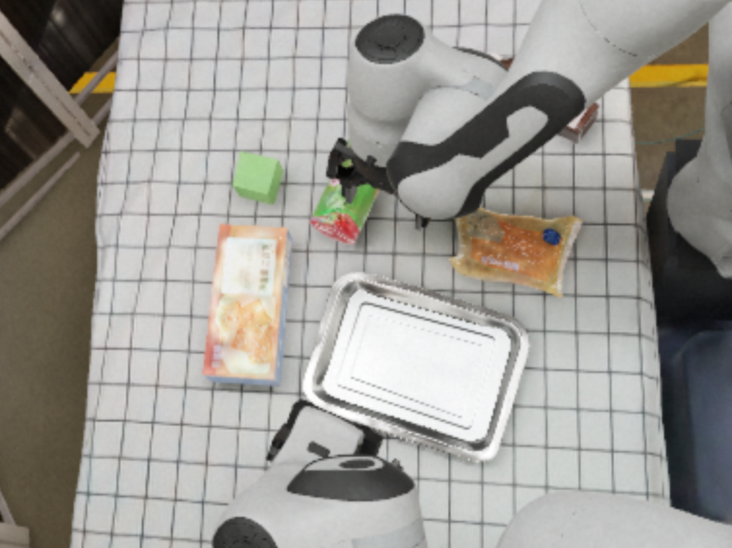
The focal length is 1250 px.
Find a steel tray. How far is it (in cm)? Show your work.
Location: (470, 356)
Edge pixels: (318, 334), (516, 396)
Size in pixels = √((516 − 318)² + (396 − 334)²) = 207 px
Real size ≈ 25.6 cm
Distance = focal length × real size ÷ size in pixels = 1250 × 25.6 ÷ 207 = 154.6 cm
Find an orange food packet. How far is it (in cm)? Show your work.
Location: (507, 257)
Edge pixels: (458, 233), (566, 256)
Size in pixels = √((566 − 458)² + (256 − 233)²) = 110 px
Real size ≈ 13.8 cm
Distance = focal length × real size ÷ size in pixels = 1250 × 13.8 ÷ 110 = 156.8 cm
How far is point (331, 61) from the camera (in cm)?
177.4
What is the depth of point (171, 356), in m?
1.672
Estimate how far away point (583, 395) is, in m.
1.537
